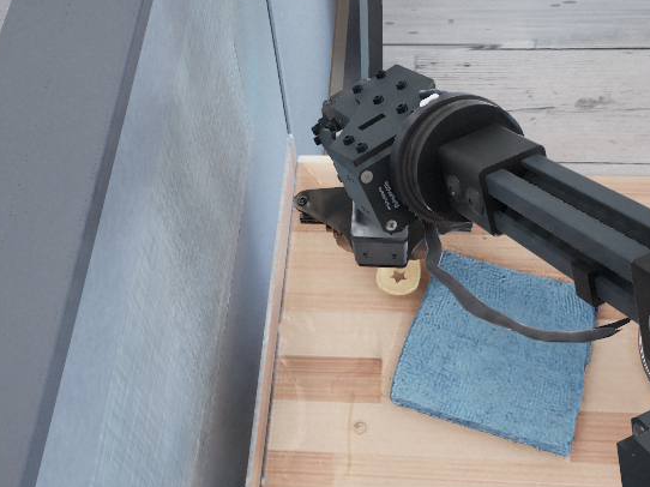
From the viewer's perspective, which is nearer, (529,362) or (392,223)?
(392,223)

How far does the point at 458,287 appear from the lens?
0.327m

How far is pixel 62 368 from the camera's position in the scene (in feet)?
1.030

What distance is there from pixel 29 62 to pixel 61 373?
144mm

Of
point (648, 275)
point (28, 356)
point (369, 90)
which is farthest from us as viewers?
point (369, 90)

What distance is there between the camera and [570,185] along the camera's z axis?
262 mm

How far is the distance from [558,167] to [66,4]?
24.0cm

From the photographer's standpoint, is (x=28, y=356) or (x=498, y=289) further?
(x=498, y=289)

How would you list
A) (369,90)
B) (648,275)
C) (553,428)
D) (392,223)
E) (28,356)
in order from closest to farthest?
(648,275) → (28,356) → (392,223) → (369,90) → (553,428)

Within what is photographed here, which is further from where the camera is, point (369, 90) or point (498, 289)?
point (498, 289)

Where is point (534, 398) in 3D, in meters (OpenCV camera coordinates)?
(0.120, 0.089, 0.513)

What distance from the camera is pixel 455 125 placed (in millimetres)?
308

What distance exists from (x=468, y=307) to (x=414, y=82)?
9.7 cm

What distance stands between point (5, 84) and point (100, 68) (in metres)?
0.040

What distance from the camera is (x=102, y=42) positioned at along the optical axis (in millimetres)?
384

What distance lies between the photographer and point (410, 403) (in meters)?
0.520

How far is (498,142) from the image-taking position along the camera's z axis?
29.8 cm

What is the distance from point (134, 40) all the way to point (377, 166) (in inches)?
5.36

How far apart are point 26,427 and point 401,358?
0.283 m

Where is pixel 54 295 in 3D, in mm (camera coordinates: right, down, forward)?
(-97, 19, 317)

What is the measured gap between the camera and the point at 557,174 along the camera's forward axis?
270mm

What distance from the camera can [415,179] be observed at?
0.312 m

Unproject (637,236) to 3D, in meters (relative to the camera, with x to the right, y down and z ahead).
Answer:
(0.083, -0.002, 0.237)
